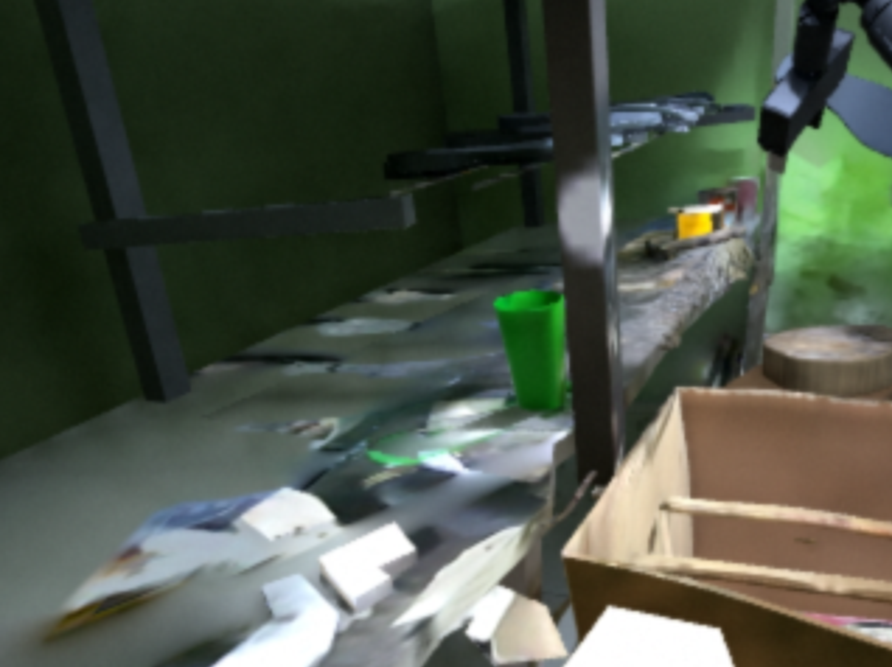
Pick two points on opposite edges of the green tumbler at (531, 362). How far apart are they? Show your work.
True span ≈ 12.7 cm
Opposite edges: (528, 291), (534, 411)
Apparent span = sqrt((534 - 528)^2 + (411 - 291)^2) = 120 px
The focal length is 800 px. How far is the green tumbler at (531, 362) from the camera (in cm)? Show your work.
Distance = focal length * true span / apparent span = 800 * 12.7 / 120 = 84.7 cm
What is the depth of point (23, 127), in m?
1.02
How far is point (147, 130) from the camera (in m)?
1.22
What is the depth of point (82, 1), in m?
0.89
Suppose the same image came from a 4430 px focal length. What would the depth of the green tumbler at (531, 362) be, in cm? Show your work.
Distance = focal length * true span / apparent span = 4430 * 12.7 / 120 = 468.8 cm
